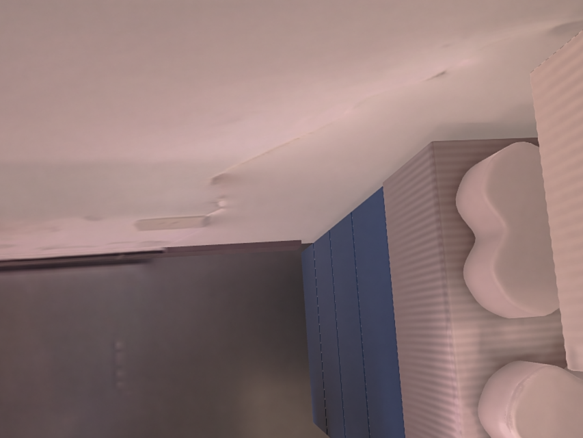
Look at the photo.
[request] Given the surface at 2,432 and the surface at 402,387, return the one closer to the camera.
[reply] The surface at 402,387.
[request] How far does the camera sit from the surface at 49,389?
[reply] ~46.0 inches.
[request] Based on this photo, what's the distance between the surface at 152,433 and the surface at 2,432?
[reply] ~9.7 inches.
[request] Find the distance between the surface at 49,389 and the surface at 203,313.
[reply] ~11.2 inches.
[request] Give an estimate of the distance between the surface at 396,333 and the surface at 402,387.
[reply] ~1.9 inches.
